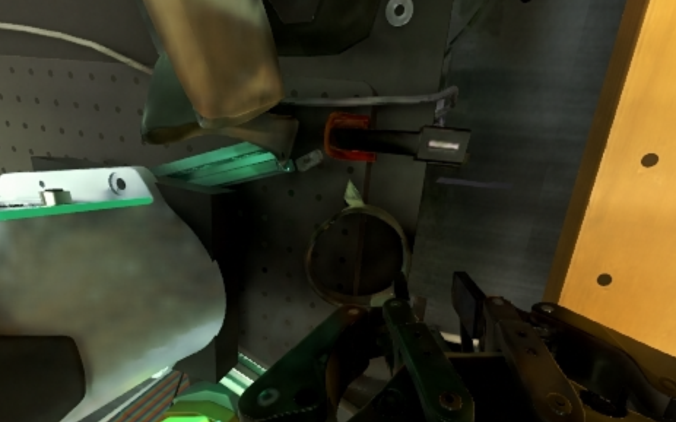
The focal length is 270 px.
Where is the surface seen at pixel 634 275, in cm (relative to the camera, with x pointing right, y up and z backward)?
(20.2, -4.3, -15.2)

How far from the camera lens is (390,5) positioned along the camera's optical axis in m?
0.204

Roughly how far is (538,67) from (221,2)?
1.078 m

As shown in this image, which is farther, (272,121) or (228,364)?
(228,364)

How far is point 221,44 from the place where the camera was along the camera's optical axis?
0.280ft

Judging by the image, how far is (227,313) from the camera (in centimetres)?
24.7

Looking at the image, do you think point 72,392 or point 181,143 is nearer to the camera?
point 72,392

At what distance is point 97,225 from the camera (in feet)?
0.618

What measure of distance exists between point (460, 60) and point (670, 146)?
3.036 ft

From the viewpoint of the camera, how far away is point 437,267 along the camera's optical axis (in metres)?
1.037

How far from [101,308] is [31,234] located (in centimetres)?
4.9

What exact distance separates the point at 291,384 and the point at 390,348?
0.169 ft

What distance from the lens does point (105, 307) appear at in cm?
16.9

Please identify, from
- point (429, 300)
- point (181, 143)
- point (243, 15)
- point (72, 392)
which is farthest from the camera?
point (429, 300)

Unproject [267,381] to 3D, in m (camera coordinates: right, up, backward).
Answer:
(-0.018, -0.048, -0.076)

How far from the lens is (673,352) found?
14.7 cm

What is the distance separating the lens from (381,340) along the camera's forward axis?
0.111m
